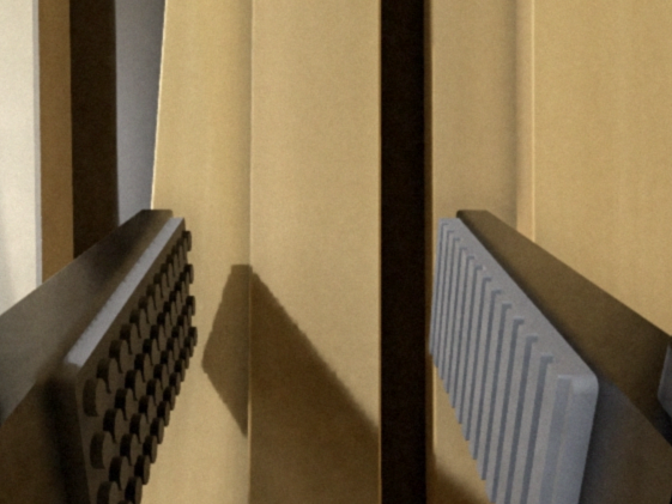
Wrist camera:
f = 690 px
Can you tell which is nearer the fingertips, the surface at 333,315 or the surface at 630,129? Return JSON. -> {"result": "surface at 333,315"}
